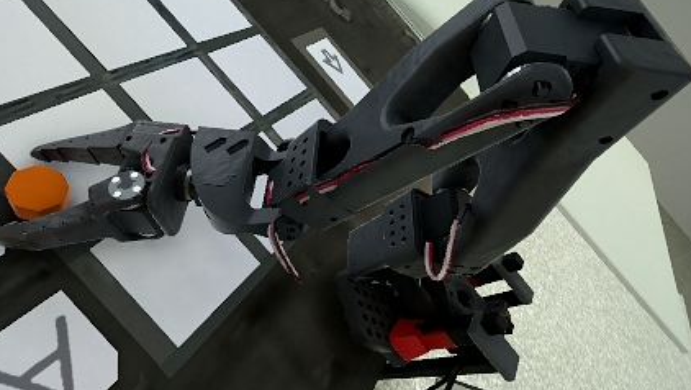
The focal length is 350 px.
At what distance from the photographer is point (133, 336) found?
0.697 feet

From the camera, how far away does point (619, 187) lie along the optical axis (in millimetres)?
1024

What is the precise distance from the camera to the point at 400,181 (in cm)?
15.9

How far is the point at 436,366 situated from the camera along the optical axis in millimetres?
285

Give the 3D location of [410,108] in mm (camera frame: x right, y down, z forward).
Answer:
(28, -40, 167)

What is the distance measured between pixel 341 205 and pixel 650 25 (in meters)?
0.129

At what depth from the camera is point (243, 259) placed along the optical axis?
0.919 feet

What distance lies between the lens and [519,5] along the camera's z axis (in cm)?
13.3

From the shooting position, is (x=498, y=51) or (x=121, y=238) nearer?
(x=498, y=51)

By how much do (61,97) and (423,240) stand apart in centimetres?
28.1

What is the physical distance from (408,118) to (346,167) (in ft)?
0.121

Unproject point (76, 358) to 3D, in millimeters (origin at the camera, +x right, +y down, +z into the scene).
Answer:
(-158, 95, 190)

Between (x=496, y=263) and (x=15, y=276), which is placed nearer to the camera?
(x=15, y=276)

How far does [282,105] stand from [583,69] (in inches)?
11.99

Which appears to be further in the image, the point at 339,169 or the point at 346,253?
the point at 346,253

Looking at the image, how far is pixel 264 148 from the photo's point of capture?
223mm

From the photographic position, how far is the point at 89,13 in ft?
0.935
